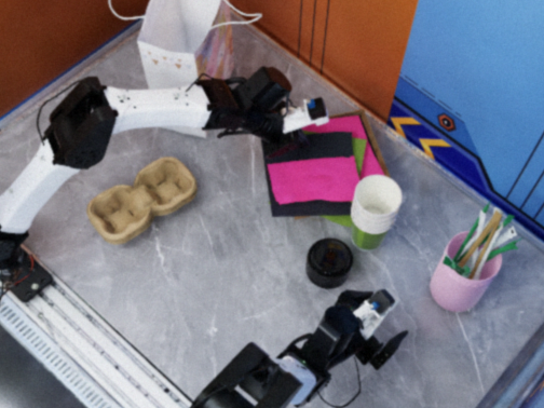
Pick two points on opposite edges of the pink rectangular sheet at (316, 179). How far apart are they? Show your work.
Real span: about 18.1 cm
Edges: (270, 182), (359, 178)
Span in pixels = sqrt((359 - 270)^2 + (182 - 178)^2) = 89 px
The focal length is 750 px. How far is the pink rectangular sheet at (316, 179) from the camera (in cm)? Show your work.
Distance = focal length * real span / span in pixels = 750 * 18.1 / 89 = 152.5 cm
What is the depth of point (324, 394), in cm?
139.2
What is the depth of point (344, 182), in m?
1.52
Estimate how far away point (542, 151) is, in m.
1.43
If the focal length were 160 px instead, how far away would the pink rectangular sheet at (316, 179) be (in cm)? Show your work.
Distance = focal length * real span / span in pixels = 160 * 18.1 / 89 = 32.5 cm
